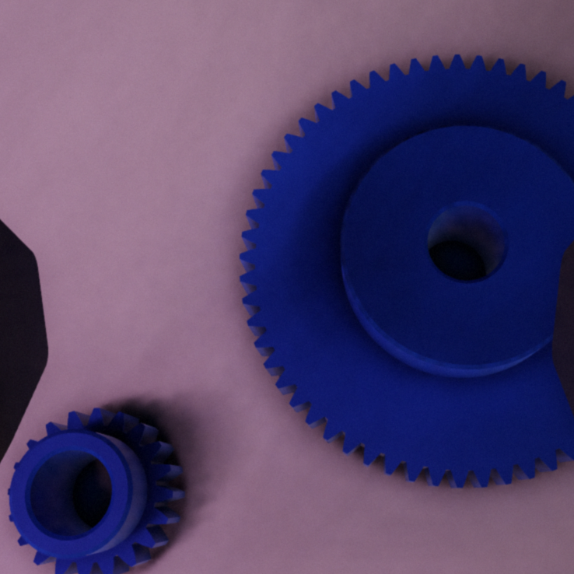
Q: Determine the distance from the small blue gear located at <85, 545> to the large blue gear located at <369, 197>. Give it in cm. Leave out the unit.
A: 5.7
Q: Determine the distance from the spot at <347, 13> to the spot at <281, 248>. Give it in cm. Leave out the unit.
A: 4.4
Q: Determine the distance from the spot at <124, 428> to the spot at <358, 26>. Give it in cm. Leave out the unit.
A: 7.3
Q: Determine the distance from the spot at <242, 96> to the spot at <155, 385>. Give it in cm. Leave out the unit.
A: 4.7
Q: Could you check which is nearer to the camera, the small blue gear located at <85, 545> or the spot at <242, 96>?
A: small blue gear located at <85, 545>
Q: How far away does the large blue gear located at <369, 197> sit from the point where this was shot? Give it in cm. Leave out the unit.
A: 13.5
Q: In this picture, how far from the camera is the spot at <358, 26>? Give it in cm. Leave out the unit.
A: 16.1
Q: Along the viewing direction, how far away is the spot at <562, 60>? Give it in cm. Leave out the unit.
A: 15.8
